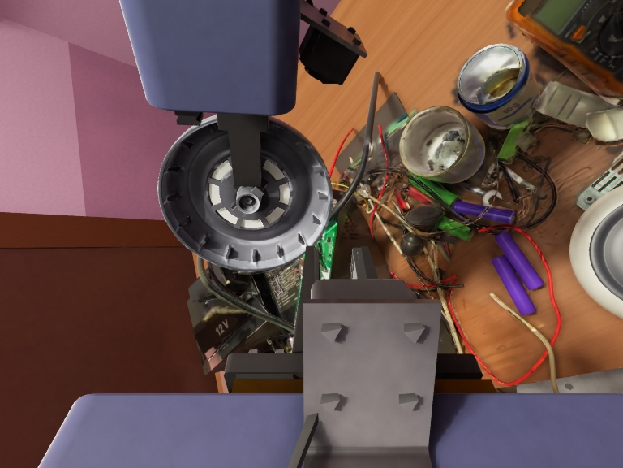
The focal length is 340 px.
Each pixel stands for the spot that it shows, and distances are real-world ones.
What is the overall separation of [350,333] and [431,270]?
0.415 metres

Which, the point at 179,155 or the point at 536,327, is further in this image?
the point at 536,327

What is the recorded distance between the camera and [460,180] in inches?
16.39

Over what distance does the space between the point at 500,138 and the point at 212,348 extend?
1.571ft

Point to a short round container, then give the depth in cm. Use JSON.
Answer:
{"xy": [491, 92], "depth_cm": 34.8}

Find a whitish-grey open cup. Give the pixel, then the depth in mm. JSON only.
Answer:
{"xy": [461, 145], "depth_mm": 419}

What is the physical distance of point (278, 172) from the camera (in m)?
0.205

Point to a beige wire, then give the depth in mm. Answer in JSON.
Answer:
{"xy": [504, 307], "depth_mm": 387}

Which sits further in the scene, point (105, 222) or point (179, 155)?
point (105, 222)

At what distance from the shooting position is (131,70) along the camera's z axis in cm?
96.4

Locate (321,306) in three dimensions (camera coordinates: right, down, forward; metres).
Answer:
(0.002, 0.014, 0.066)

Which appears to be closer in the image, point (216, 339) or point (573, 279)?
point (573, 279)

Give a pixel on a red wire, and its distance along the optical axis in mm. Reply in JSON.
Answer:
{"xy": [547, 269], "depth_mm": 362}

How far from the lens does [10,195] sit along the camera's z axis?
2.118ft

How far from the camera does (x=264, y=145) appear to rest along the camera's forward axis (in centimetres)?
19.6

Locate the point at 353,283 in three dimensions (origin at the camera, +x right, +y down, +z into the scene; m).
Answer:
(0.010, 0.012, 0.079)

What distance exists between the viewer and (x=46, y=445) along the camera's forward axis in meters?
0.547

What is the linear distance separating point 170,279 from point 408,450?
2.674 feet

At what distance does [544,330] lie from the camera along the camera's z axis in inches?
14.44

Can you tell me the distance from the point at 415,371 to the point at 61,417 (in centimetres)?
73.0

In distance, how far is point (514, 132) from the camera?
0.375 meters
